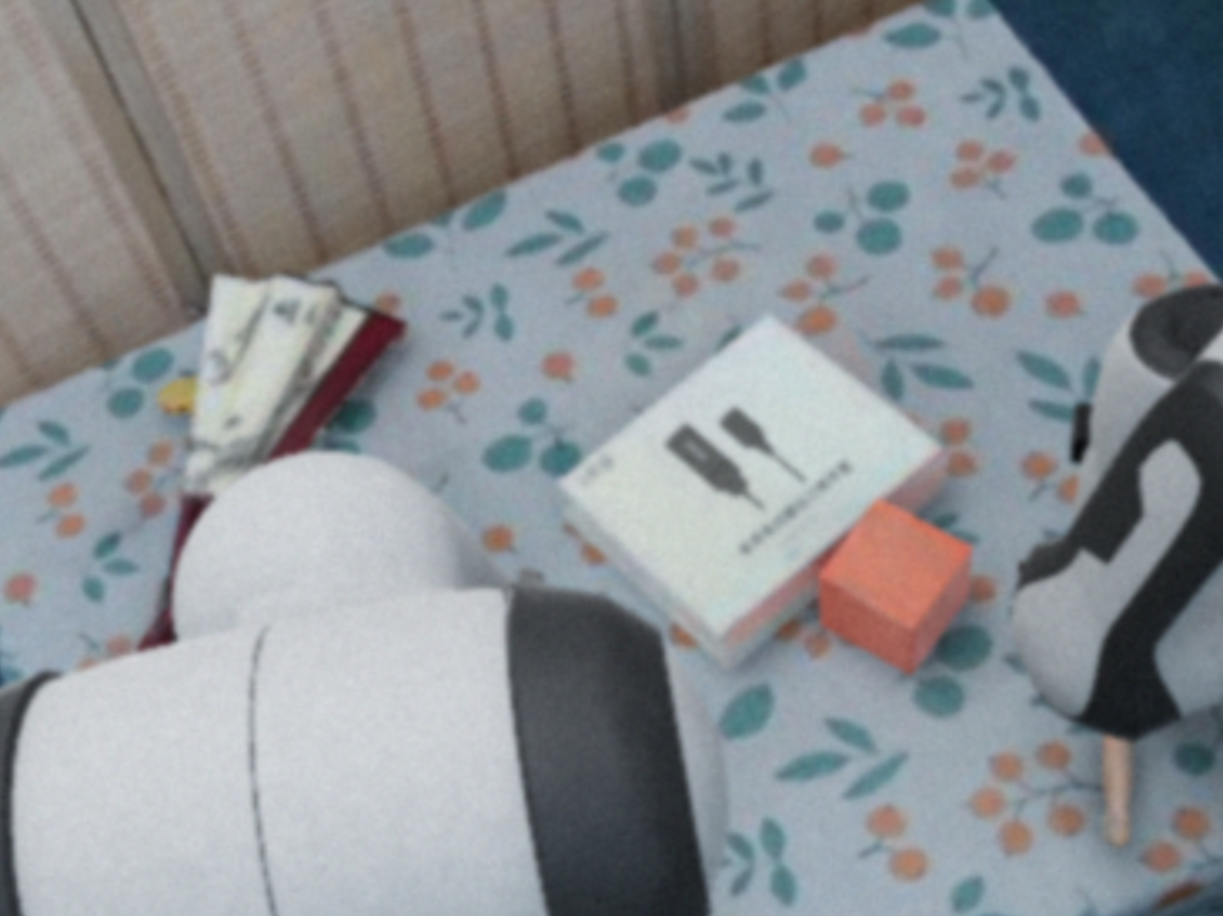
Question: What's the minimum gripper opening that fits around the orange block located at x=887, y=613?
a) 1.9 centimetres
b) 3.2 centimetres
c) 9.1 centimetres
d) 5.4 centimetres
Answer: c

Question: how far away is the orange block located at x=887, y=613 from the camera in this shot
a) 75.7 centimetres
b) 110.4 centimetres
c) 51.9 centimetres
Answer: b

